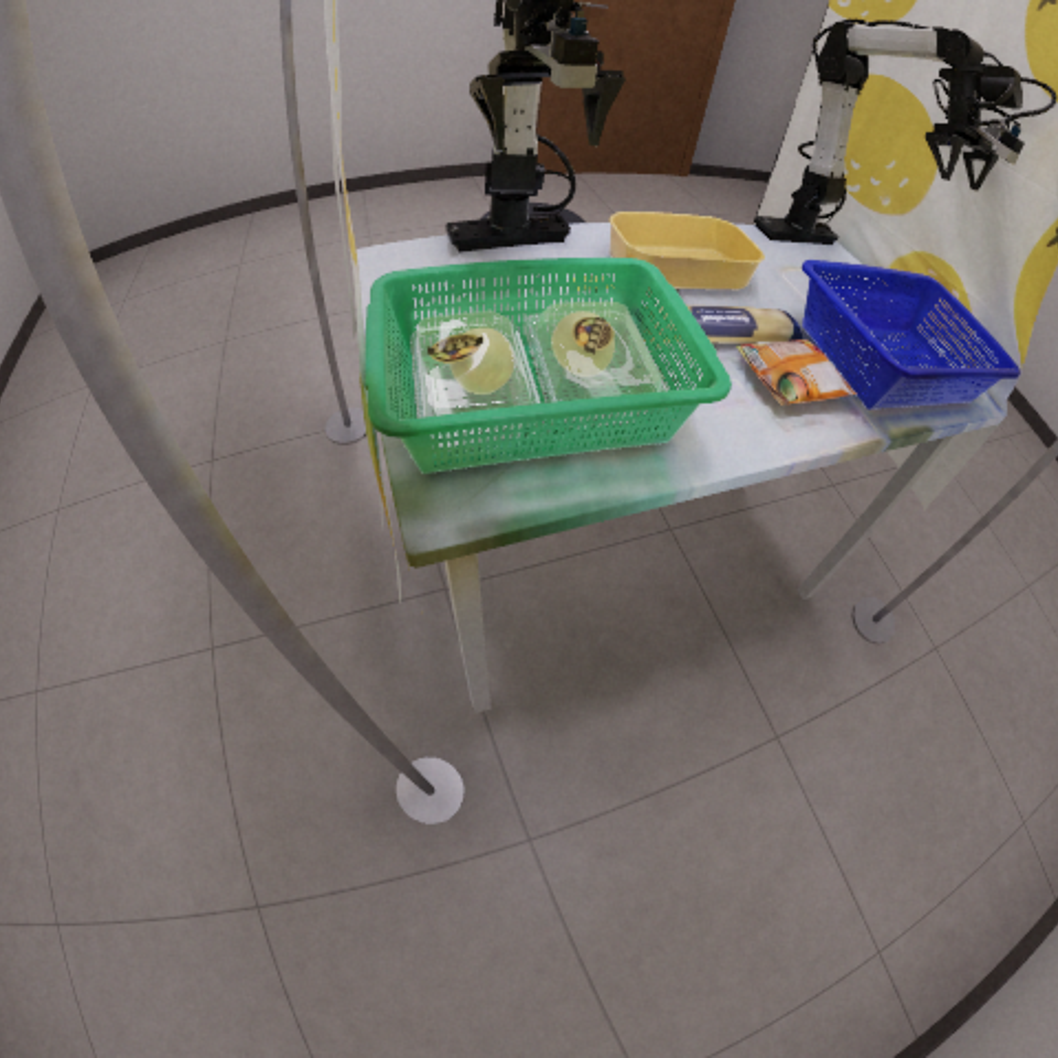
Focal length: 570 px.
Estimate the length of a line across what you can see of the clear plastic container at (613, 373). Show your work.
Real size ~ 12.7 cm
Edges: (531, 354), (645, 344)
Apparent size = sqrt((645 - 531)**2 + (354 - 344)**2) = 114 px
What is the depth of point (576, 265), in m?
0.630
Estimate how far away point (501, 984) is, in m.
0.827
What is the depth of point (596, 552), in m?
1.411
